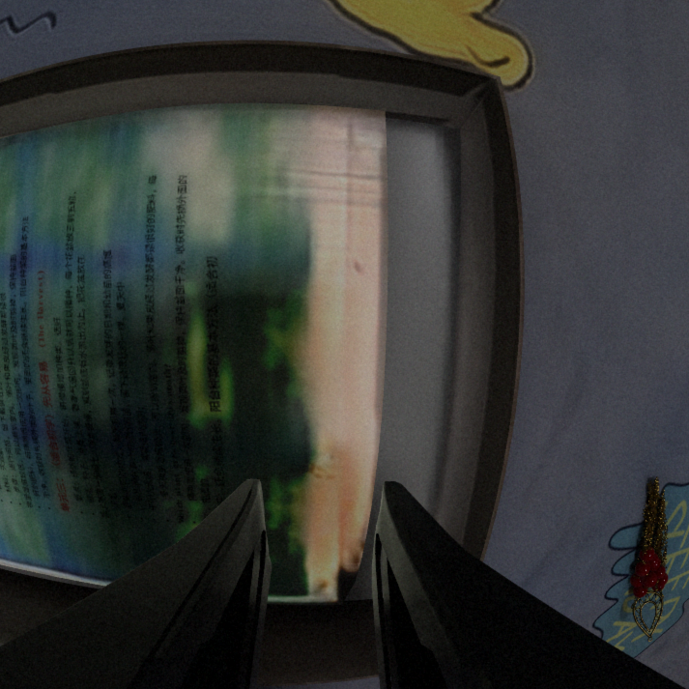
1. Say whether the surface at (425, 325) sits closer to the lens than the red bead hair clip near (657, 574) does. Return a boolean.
True
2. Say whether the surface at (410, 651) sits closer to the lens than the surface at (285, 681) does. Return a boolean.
True
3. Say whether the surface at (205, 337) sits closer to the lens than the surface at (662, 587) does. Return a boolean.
True
